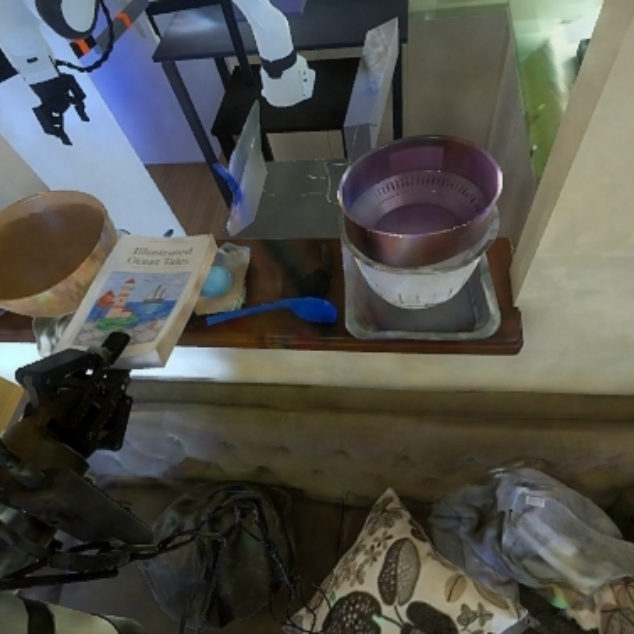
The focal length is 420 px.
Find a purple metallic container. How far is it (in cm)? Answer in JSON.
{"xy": [420, 198], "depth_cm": 74.5}
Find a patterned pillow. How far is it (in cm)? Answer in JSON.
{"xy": [375, 599], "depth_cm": 92.6}
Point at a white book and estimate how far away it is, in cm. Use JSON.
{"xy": [130, 284], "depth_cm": 49.4}
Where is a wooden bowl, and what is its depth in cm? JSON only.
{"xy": [54, 255], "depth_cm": 90.3}
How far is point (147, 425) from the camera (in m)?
1.123
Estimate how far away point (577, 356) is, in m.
0.909
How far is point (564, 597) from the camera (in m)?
0.966
